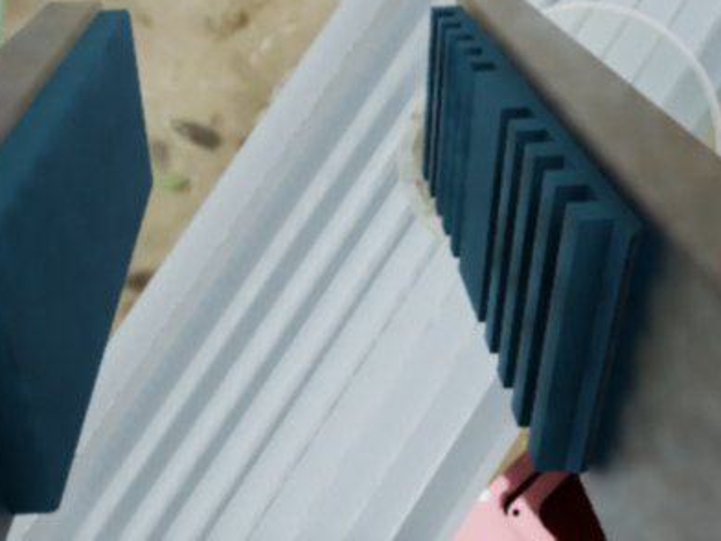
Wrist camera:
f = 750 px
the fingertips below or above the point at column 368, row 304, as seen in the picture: Above.
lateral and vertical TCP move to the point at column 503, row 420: Right: 5.0 centimeters / down: 10.0 centimeters.
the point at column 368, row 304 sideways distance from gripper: Right: 2.1 centimeters.
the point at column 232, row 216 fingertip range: 11.3 centimeters.
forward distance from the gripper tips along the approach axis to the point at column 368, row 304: 7.1 centimeters.
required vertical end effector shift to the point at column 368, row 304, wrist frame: Down: 8.5 centimeters.
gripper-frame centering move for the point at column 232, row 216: Left: 1.3 centimeters / down: 6.9 centimeters.
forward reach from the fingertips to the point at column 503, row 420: 4.6 centimeters.
